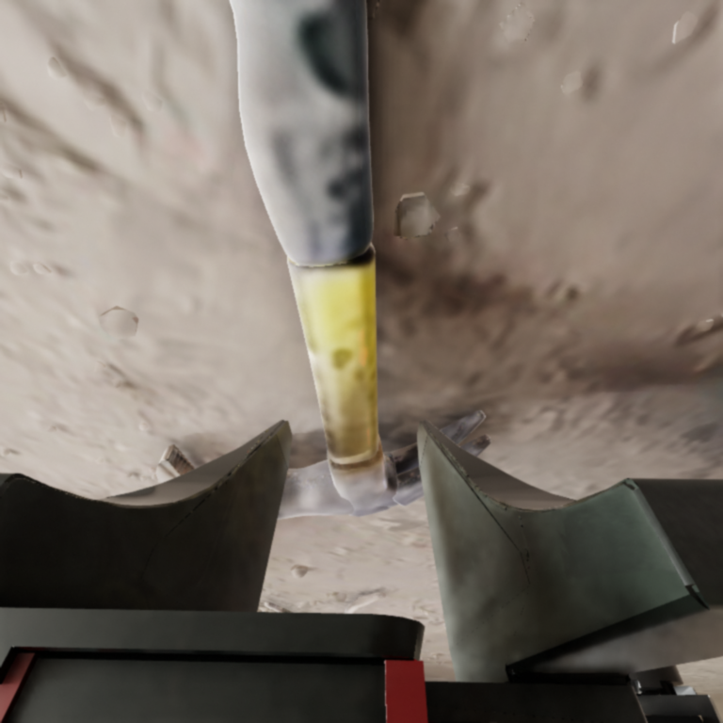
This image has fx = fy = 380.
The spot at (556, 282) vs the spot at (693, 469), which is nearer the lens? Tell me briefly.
Should be the spot at (556, 282).

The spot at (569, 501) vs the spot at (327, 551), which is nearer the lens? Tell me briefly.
Should be the spot at (569, 501).

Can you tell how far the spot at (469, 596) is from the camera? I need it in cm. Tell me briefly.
The camera is 8.6 cm from the spot at (469, 596).

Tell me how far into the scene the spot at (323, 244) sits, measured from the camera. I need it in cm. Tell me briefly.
About 8.3 cm.

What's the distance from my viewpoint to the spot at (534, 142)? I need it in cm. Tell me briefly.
Maybe 8.6 cm.

